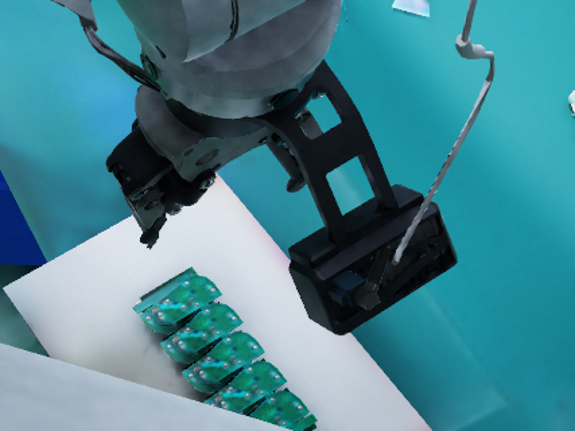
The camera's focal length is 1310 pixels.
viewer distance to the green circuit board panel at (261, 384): 0.679 metres
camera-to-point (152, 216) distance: 0.642 metres
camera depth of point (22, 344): 1.546 metres
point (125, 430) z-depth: 0.146 metres
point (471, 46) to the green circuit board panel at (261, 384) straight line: 0.271 metres
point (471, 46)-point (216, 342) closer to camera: point (471, 46)
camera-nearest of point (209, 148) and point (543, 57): point (209, 148)
